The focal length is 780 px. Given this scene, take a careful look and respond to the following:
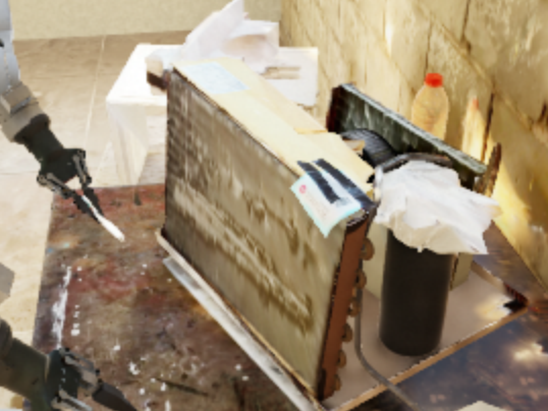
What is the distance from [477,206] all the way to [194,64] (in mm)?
436

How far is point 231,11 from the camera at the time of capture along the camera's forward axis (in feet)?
5.961

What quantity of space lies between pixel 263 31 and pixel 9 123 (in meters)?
0.765

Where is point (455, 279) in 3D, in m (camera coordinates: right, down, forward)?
(0.270, 0.111, 1.148)

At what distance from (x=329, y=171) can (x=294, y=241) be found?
95 mm

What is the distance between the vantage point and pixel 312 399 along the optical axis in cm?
95.6

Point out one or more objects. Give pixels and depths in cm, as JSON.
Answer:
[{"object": "crumpled white sheet", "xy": [430, 212], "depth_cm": 84.7}]

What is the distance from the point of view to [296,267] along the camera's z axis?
0.923 meters

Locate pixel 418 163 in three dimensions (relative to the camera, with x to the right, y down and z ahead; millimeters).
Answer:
(184, -53, 985)

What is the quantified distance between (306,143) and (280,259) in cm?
14.5

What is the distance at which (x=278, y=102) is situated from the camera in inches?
40.10

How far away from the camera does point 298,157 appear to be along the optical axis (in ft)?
2.951

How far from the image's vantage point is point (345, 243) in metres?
0.827

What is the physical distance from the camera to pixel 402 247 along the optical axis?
94.2cm

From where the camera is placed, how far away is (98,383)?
0.856 metres
